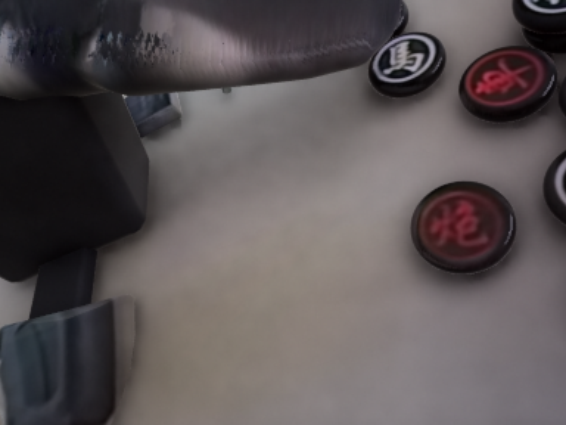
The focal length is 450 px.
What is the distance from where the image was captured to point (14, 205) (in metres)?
0.26

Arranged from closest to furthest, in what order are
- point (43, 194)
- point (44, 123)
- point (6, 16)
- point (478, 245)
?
point (6, 16)
point (478, 245)
point (44, 123)
point (43, 194)

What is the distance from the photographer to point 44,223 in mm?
277

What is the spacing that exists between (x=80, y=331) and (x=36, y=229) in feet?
0.27

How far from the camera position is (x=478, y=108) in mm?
223

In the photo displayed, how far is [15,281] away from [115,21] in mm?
247

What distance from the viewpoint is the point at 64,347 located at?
0.774ft

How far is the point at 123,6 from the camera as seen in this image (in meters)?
0.16

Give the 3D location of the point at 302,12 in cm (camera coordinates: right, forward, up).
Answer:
(0.9, 19.0, 8.5)

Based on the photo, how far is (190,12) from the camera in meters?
0.17

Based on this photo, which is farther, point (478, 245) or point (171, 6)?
point (478, 245)

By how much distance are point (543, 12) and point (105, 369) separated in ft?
0.95

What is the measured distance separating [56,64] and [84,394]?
164mm

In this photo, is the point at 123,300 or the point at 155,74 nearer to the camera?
the point at 155,74

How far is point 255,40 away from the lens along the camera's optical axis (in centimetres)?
19.0

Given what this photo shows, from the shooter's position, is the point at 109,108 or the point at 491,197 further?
the point at 109,108

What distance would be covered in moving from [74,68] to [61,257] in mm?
172

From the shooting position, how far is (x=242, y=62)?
0.20m

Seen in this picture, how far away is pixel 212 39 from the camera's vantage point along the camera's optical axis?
0.599ft

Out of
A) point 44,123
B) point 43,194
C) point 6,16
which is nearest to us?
point 6,16

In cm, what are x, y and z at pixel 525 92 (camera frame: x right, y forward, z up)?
(11.7, 21.4, 5.8)

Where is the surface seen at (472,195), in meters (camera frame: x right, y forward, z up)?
(0.086, 0.202, 0.008)

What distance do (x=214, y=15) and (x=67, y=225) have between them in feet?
0.56
